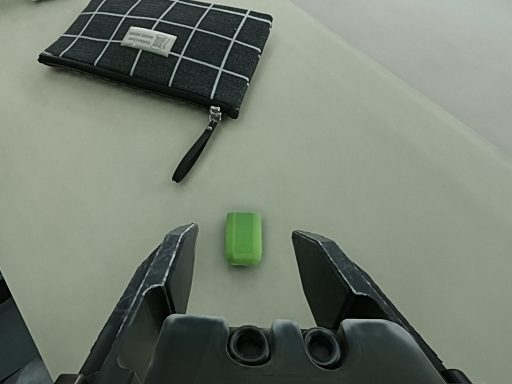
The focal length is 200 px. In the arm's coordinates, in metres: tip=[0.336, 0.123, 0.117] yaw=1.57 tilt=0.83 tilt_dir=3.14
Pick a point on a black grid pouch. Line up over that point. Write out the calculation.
Black grid pouch: at (185, 60)
Spot straight below the gripper: (241, 244)
Offset right in the image ≈ -0.054 m
Offset up in the image ≈ 0.174 m
Image right, in the arm's axes = (cos(yaw), sin(yaw)) = (cos(1.57), sin(1.57)) = (0.001, 1.000)
Image up, in the arm's axes = (-sin(yaw), cos(yaw)) = (-1.000, 0.001)
Move = offset right * image right + offset up * image up = -0.054 * (0.001, 1.000) + 0.174 * (-1.000, 0.001) = (-0.174, -0.054) m
New position = tip + move = (0.336, 0.123) + (-0.174, -0.054) = (0.162, 0.069) m
Length of the move = sqrt((-0.174)^2 + (-0.054)^2) = 0.182 m
Lined up to begin with (within 0.02 m)? 0.182 >= 0.02, so no
